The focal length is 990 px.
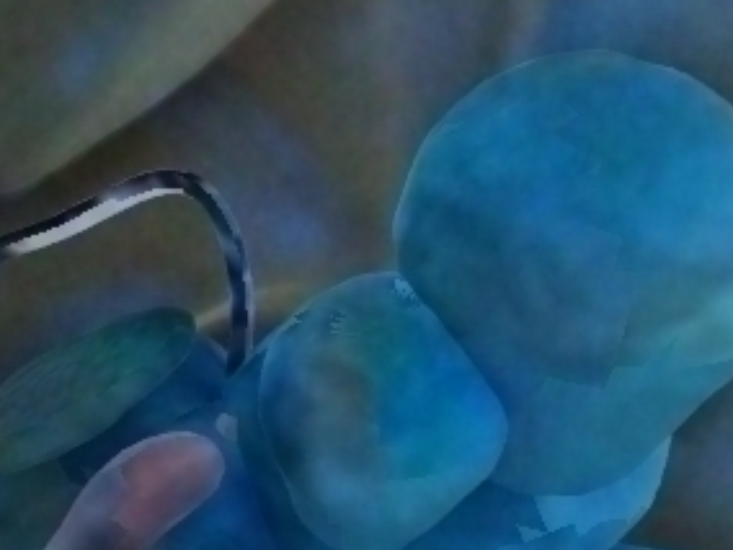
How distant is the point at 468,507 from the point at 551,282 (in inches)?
0.87

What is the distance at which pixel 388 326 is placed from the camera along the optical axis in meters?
0.060

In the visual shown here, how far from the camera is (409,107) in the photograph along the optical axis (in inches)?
3.82

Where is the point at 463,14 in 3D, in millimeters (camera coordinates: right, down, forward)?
(8, -22, 86)

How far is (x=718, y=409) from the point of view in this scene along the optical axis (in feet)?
0.299

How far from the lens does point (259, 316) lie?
0.125 m

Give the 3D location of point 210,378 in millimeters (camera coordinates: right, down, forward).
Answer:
(-14, 9, 85)

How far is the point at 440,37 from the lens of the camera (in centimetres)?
8.9

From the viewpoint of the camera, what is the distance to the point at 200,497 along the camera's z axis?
0.245 feet

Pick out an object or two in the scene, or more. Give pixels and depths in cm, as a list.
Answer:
- blue plush toy [166, 481]: 7.3 cm

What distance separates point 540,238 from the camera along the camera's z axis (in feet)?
0.181

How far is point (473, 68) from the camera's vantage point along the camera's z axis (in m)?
0.090
